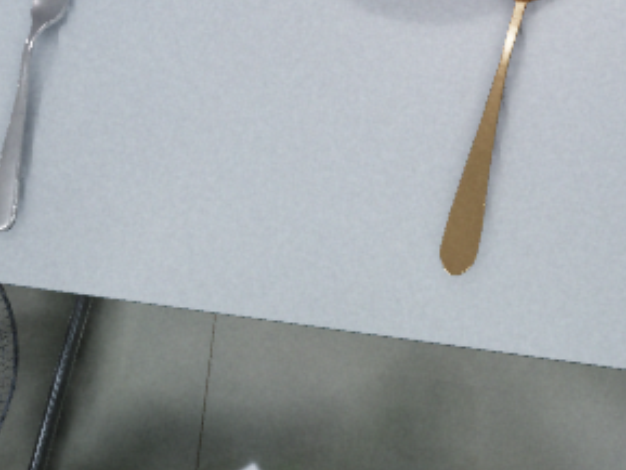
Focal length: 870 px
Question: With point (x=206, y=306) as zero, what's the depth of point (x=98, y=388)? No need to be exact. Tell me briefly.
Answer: 0.9 metres behind.

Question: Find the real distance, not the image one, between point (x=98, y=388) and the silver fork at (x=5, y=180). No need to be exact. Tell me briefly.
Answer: 0.9 metres

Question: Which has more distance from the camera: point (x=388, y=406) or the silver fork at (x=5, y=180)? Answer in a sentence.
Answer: I think point (x=388, y=406).

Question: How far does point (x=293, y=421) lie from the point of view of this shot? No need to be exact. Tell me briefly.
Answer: About 1.2 metres from the camera.

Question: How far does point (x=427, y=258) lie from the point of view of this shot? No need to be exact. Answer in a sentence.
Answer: I'd say 0.5 metres.

